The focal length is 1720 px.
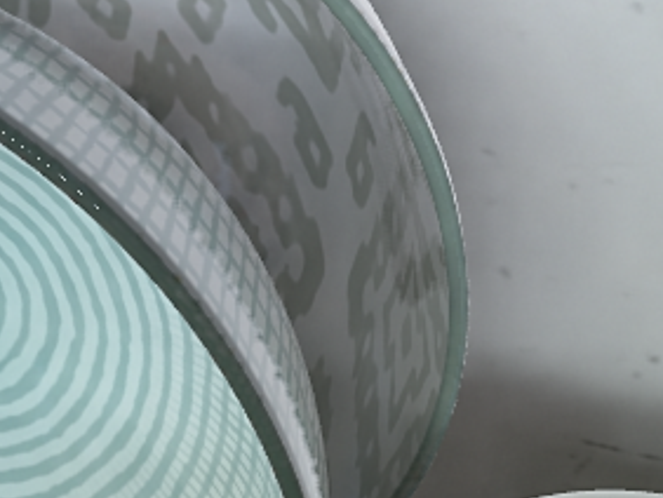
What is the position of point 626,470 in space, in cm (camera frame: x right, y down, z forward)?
(4.8, 3.6, 27.8)

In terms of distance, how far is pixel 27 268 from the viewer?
192 mm

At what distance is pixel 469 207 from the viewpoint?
10.10 inches

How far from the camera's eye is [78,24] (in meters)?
0.24

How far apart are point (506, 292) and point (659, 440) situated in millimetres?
36

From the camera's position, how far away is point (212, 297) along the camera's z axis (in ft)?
0.45

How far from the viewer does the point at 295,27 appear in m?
0.23

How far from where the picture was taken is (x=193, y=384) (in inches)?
7.33

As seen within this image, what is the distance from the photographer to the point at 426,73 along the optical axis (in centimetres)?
24.6

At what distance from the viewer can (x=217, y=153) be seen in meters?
0.24

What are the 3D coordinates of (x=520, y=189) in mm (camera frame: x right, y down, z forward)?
(28, -9, 253)

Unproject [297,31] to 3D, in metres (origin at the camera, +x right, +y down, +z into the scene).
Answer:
(-0.004, -0.028, 0.225)

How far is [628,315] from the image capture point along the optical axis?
0.26 metres
